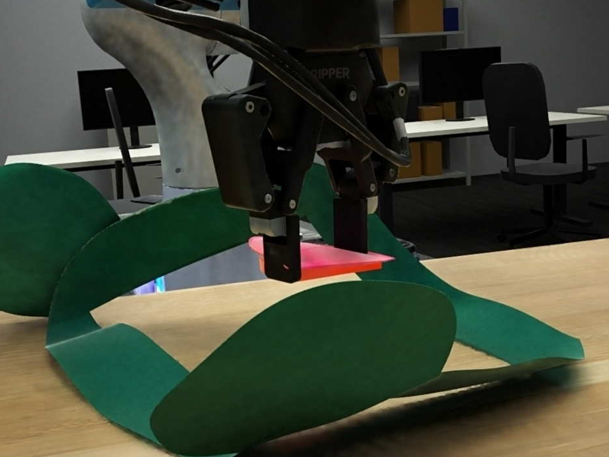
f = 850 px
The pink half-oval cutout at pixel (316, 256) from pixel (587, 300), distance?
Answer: 218 millimeters
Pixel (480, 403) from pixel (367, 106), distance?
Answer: 185 millimeters
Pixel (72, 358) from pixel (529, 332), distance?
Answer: 259 millimeters
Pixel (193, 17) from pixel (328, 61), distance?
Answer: 122 millimeters
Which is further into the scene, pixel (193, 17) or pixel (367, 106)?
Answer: Pixel (367, 106)
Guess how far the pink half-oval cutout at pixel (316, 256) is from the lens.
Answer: 478 millimeters
